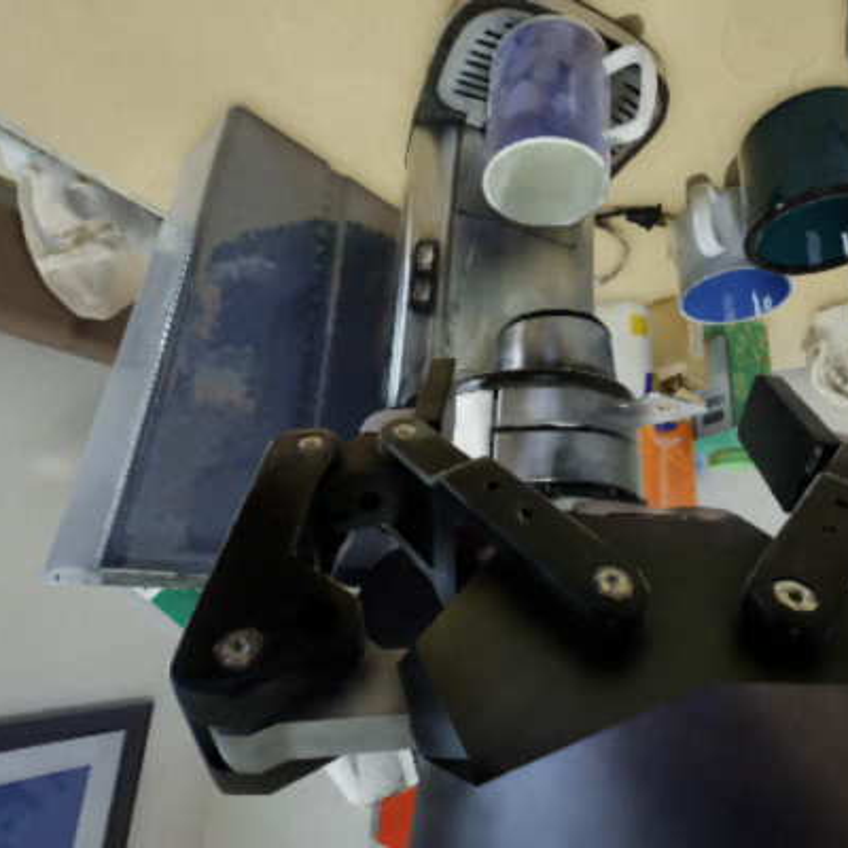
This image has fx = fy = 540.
width (the blue patterned mug at pixel (560, 66)) - 0.094 m
spatial distance the blue patterned mug at pixel (560, 66) to the drip tray at pixel (450, 85) - 0.098 m
